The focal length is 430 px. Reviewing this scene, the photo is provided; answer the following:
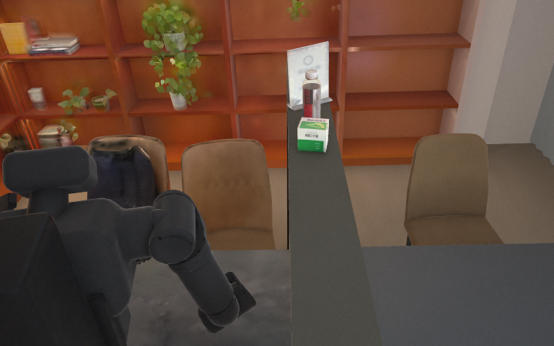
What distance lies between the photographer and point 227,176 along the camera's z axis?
2.031m

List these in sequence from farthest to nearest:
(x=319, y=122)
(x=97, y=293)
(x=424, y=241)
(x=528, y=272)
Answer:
(x=424, y=241)
(x=528, y=272)
(x=319, y=122)
(x=97, y=293)

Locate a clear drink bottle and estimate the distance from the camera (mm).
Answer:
[311, 104], 1344 mm

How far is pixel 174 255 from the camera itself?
81.7 cm

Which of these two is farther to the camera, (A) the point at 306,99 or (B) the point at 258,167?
(B) the point at 258,167

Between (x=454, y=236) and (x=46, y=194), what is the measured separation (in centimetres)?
172.4

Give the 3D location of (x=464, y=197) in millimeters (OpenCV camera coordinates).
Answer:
(897, 119, 2084)

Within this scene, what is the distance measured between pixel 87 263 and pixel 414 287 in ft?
3.346

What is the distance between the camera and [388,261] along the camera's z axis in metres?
1.489

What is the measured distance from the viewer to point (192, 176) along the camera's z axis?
198.8cm

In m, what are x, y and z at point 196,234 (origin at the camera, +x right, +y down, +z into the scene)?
(-0.168, 0.129, 0.910)

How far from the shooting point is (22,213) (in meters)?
0.816

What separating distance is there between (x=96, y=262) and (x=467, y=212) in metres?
1.838

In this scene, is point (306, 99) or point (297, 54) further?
point (297, 54)

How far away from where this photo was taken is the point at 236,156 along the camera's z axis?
200.7cm

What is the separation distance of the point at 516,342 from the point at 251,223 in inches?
47.23

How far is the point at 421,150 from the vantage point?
1.984 meters

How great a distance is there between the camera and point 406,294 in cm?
136.5
